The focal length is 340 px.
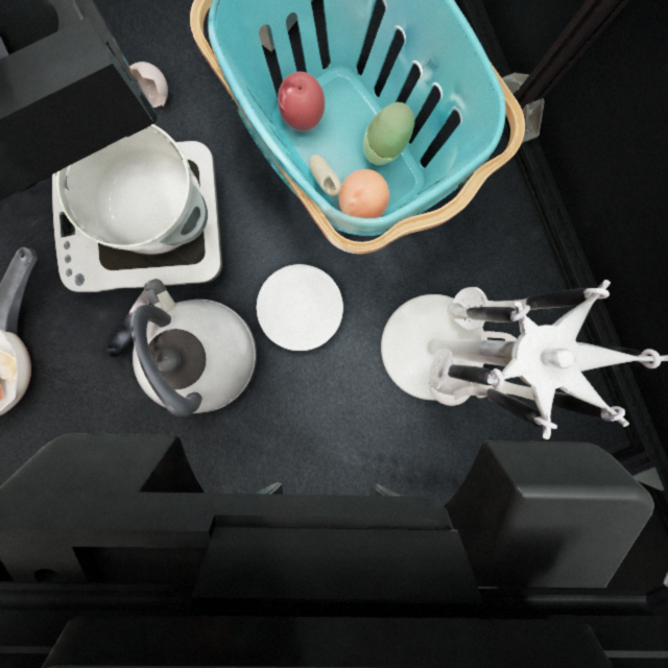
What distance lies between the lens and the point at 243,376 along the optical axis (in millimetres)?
360

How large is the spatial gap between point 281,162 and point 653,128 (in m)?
0.30

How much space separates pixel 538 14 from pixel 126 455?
0.49m

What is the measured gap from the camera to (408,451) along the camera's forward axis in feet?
1.30

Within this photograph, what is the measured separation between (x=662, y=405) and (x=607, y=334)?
0.09 metres

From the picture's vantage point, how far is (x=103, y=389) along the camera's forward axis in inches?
15.32

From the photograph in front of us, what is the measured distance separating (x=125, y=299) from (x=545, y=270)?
1.618 ft

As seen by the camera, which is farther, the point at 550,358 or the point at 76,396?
the point at 76,396

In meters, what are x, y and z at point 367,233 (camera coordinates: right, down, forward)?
(0.029, -0.086, 0.289)

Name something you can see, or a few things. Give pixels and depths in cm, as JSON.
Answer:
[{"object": "white plate", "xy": [306, 324], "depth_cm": 39.3}, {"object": "white utensil stand", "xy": [564, 357], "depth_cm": 17.6}, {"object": "white kettle", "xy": [212, 331], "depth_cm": 33.2}, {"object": "utensils", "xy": [500, 313], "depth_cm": 20.8}]

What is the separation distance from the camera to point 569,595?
3.9 centimetres

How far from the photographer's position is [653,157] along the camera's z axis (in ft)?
0.93

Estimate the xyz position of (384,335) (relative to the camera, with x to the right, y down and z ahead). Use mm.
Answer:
(59, 2, 392)

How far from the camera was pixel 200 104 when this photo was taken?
395 mm

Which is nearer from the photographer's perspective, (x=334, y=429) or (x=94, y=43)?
(x=94, y=43)

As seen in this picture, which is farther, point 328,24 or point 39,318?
point 39,318

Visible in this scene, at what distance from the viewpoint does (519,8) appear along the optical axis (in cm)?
34.8

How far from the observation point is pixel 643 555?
0.40 m
